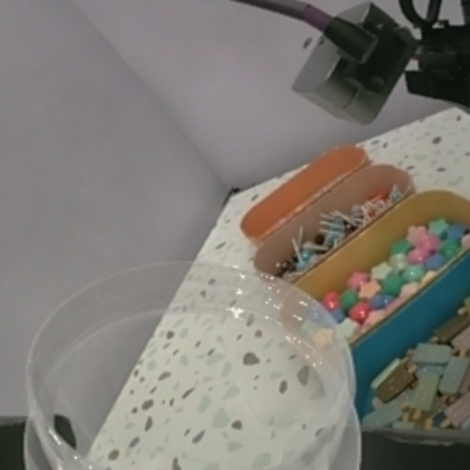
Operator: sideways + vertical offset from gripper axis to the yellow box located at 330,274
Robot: 10.9 cm right / 6.9 cm down
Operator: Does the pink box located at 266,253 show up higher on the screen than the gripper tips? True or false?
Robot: true
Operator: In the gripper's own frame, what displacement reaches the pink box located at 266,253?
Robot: 6.3 cm right / 8.6 cm down / 33.7 cm forward
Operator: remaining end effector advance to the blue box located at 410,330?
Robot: 14.0 cm
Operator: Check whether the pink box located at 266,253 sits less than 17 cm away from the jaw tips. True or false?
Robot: false
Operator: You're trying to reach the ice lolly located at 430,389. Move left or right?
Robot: right
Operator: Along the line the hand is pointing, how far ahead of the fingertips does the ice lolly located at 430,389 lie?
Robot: 9.8 cm
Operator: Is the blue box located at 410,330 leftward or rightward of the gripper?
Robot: right
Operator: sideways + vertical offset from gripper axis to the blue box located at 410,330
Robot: 14.2 cm right / 6.7 cm down
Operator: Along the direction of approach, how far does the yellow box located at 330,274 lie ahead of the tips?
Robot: 24.2 cm
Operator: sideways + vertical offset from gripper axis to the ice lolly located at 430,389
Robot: 14.4 cm right / 8.6 cm down
